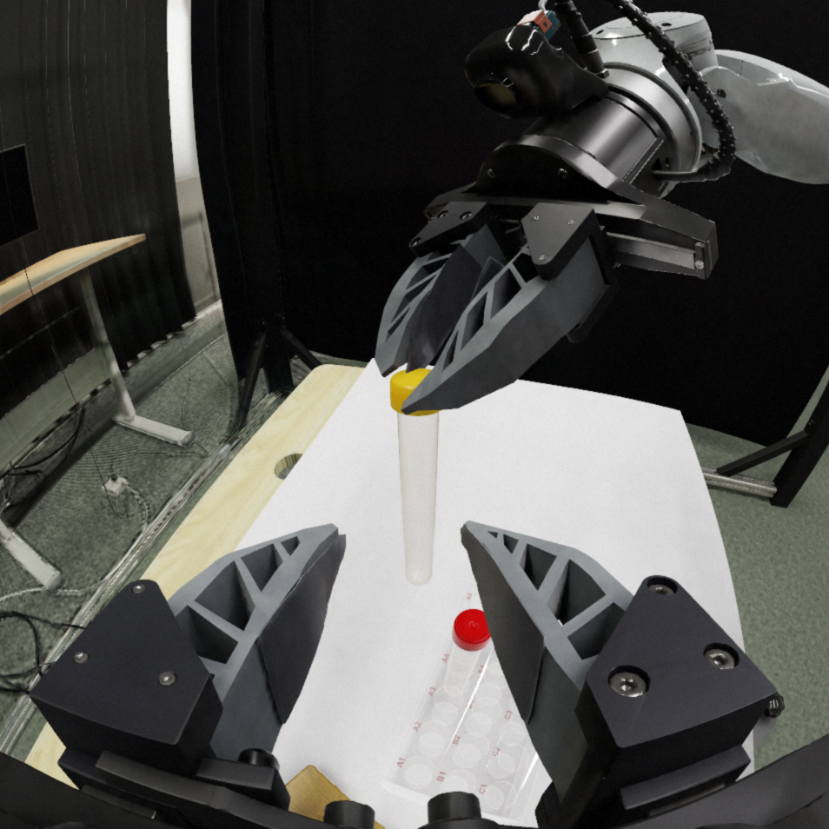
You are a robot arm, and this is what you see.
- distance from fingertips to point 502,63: 165 mm.
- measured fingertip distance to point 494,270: 95 mm.
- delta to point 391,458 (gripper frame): 17 mm to the left / 85 mm down / 354 mm forward.
